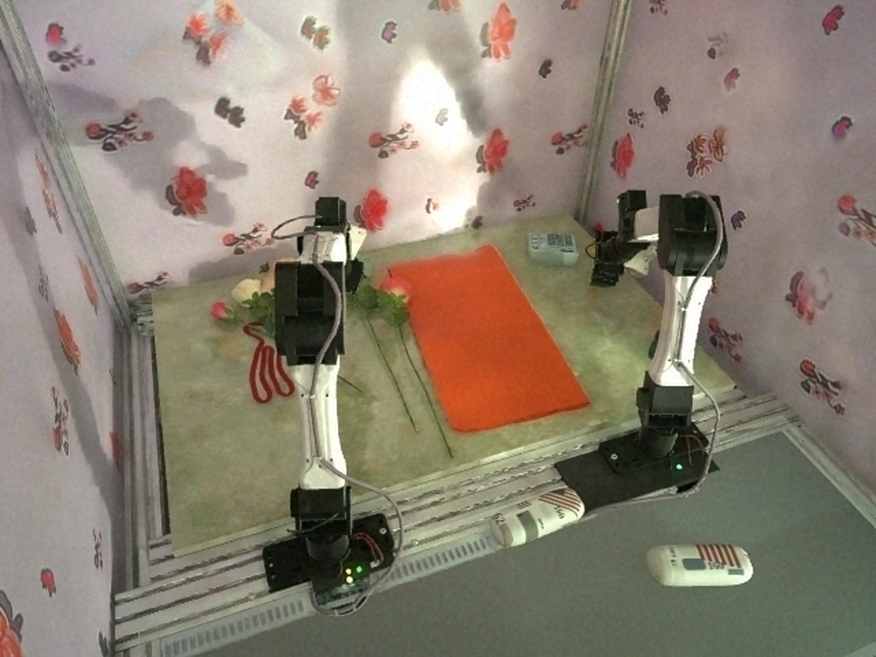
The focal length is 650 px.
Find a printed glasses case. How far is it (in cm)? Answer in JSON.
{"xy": [698, 561], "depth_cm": 98.9}
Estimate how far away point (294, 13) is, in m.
1.26
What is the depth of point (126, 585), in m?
1.04
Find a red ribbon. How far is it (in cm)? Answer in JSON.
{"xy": [271, 366], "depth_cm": 134.2}
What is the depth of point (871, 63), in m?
0.99
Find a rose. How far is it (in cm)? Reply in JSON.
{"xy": [251, 289], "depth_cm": 145.5}
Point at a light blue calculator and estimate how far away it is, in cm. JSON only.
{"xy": [567, 253], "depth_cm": 159.4}
